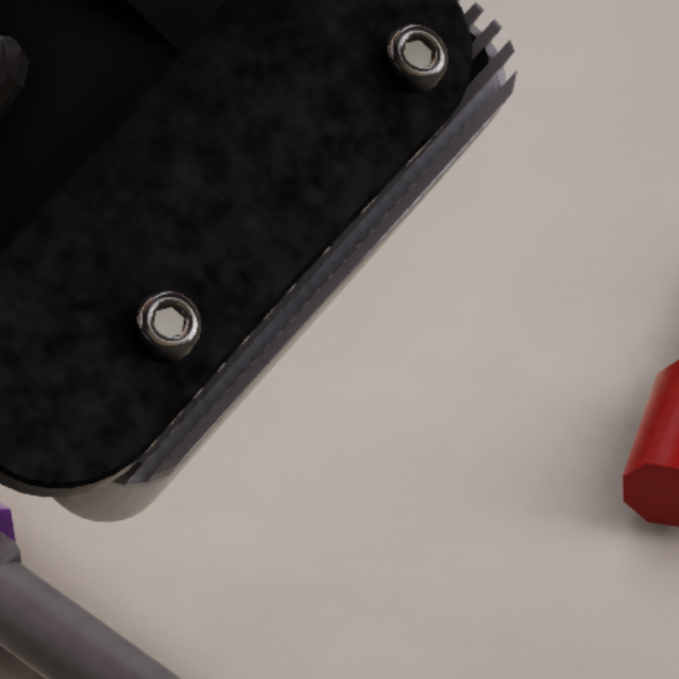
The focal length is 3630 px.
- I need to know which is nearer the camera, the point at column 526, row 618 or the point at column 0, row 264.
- The point at column 0, row 264.
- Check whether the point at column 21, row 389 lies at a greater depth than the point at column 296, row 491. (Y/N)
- N.
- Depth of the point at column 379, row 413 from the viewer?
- 23.3 inches.
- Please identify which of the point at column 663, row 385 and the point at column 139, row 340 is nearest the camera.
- The point at column 139, row 340.
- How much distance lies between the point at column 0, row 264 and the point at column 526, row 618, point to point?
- 7.5 inches.
